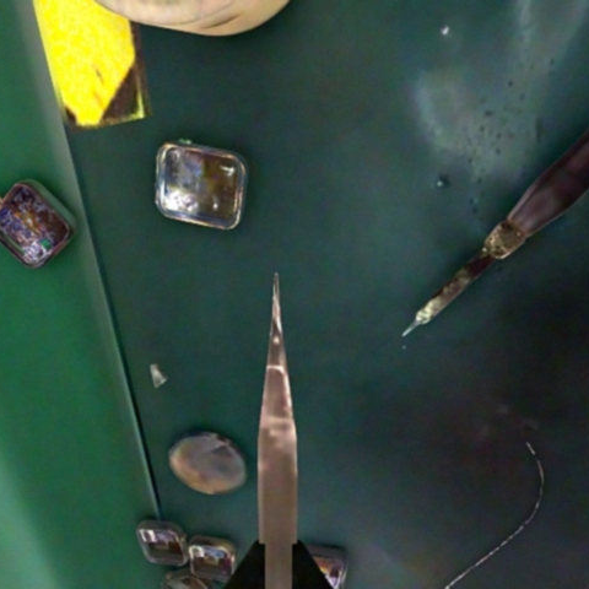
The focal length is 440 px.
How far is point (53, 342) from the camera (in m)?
0.286
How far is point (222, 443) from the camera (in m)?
0.293
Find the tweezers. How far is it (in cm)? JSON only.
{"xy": [279, 498], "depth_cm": 12.3}
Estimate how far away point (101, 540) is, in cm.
38.2
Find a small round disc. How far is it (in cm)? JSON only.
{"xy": [219, 470], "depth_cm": 30.5}
